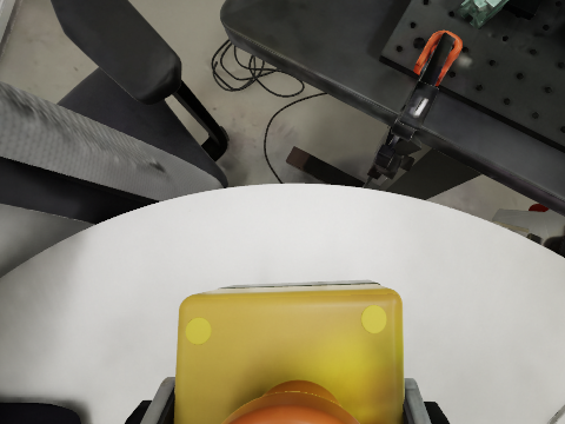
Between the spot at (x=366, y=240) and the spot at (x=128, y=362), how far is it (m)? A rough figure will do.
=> It comes to 0.23 metres.
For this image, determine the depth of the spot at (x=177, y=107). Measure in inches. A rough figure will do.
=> The depth is 44 inches.
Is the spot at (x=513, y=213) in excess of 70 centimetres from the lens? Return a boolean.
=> false
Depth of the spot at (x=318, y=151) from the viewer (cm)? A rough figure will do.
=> It's 101 centimetres away.
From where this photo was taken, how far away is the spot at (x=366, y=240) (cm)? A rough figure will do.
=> Around 23 centimetres.
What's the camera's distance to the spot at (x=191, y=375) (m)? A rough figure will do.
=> It's 0.09 metres away.
